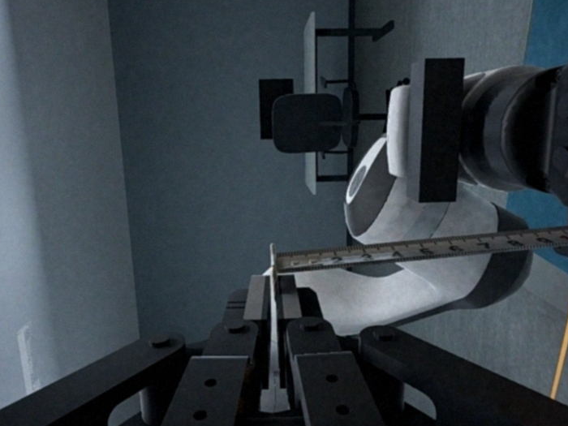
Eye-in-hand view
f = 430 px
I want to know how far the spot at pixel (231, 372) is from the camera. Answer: 85 mm
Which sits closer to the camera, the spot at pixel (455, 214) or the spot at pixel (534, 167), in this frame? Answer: the spot at pixel (534, 167)
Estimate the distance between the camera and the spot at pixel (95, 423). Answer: 87 mm
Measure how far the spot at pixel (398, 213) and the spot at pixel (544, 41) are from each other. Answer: 505 mm
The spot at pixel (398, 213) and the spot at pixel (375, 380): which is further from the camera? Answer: the spot at pixel (398, 213)
